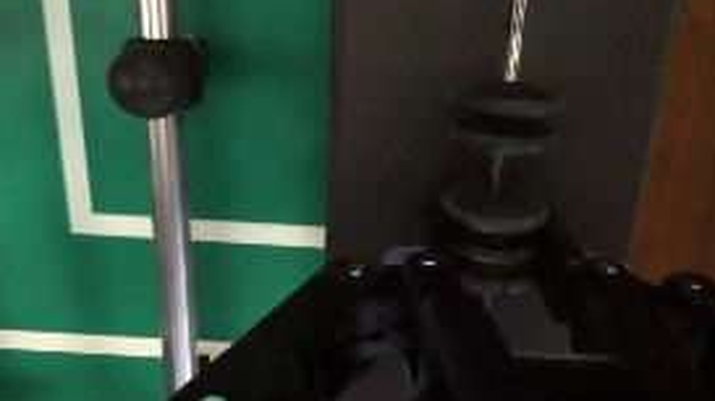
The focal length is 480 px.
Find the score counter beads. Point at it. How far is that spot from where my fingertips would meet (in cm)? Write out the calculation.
Where the fingertips would meet: pixel (484, 230), depth ~ 17.1 cm
Score counter beads: pixel (480, 242), depth ~ 14.6 cm
Ahead = object depth - fingertip depth = 14.6 - 17.1 = -2.5 cm
Right of the fingertips ~ -0.5 cm
Down from the fingertips ~ -0.1 cm
Distance = sqrt(ahead**2 + right**2 + down**2) = sqrt((-2.5)**2 + (-0.5)**2 + (-0.1)**2) = 2.6 cm
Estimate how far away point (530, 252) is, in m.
0.146
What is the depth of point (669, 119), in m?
1.031
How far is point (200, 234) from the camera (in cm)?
30.8
